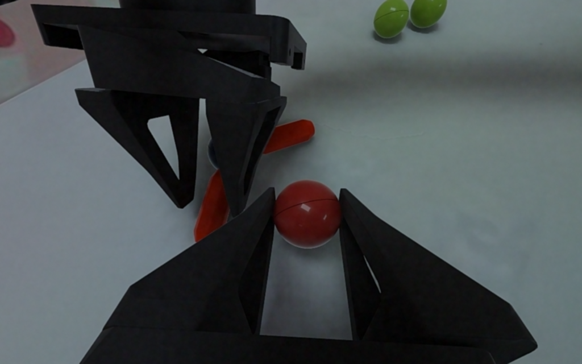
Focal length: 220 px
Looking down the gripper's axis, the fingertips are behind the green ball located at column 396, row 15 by 19.4 centimeters.
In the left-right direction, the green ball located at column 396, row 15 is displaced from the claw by 8.7 centimeters to the right.
